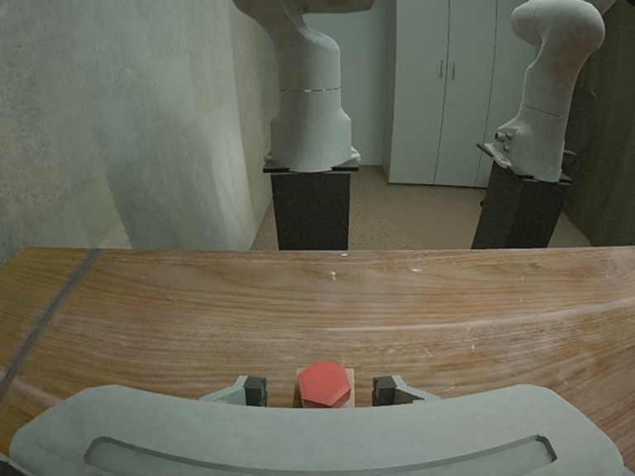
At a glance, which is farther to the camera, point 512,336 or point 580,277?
point 580,277

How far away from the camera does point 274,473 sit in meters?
0.07

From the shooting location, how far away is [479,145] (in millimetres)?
666

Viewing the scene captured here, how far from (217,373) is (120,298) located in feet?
0.50

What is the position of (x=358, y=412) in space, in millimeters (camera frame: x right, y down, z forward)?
(15, 64, 98)

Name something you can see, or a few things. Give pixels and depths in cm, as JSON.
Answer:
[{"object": "red screw", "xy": [321, 393], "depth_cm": 12.2}]

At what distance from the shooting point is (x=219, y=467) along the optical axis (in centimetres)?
6.6

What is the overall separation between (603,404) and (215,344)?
13.14 inches

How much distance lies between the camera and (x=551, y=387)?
0.560 feet

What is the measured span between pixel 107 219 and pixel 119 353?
53.6 cm

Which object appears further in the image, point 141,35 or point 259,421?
point 141,35

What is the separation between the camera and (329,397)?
121mm

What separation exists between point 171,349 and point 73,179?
1.698 feet

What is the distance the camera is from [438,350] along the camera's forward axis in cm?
21.8

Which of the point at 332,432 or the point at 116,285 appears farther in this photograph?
the point at 116,285

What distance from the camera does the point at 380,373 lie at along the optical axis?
0.21m

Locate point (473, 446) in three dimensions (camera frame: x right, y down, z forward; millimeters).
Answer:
(48, 64, 69)

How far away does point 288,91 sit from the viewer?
46.3 centimetres
